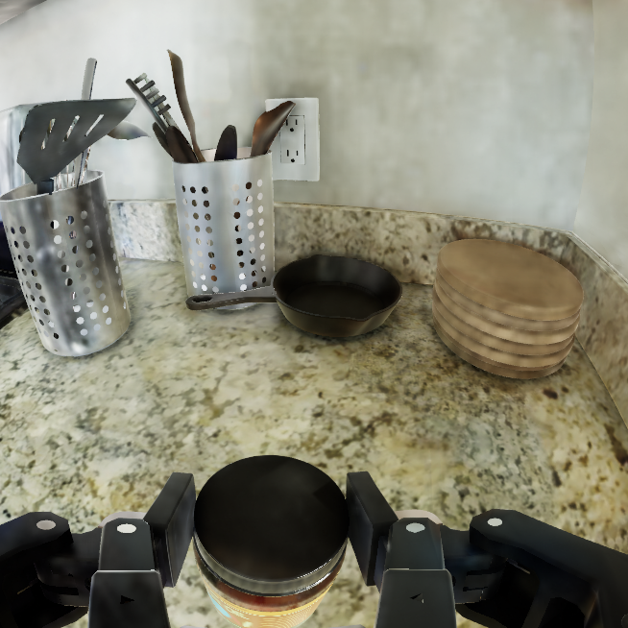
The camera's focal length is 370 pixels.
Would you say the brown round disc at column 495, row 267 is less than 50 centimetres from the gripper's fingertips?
yes
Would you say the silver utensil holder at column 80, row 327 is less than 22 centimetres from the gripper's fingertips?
no
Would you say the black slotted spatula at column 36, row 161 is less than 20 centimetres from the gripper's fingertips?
no
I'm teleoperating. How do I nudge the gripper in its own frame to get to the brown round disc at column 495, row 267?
right: 24.9 centimetres / up: 11.6 centimetres / forward: 22.8 centimetres
